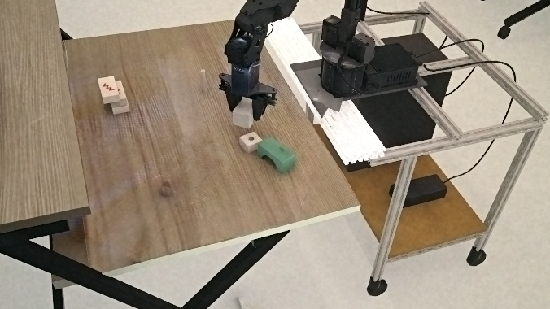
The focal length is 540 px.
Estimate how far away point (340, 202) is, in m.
0.86
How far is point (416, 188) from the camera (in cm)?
136.5
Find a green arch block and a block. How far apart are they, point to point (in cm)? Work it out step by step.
Green arch block: at (266, 146), depth ≈ 90.1 cm
Block: at (107, 95), depth ≈ 94.7 cm
Difference in the image plane ≈ 29.7 cm
Depth difference = 94.7 - 90.1 = 4.6 cm
Distance = sqrt(difference in the image plane^2 + depth difference^2) = sqrt(29.7^2 + 4.6^2) = 30.1 cm
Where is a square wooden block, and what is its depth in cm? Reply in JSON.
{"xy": [249, 144], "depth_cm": 92.2}
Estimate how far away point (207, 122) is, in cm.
98.4
